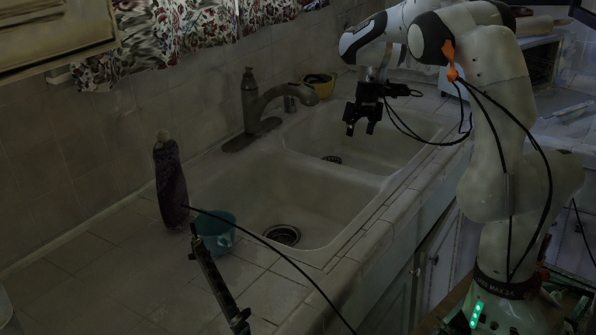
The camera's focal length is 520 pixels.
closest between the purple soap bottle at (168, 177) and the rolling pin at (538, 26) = purple soap bottle
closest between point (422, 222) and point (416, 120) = point (422, 222)
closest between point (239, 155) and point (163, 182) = point (163, 182)
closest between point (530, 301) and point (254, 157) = point (530, 301)
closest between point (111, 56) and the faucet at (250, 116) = point (111, 56)
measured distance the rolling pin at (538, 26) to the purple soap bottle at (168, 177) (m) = 1.29
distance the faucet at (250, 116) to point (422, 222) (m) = 0.59
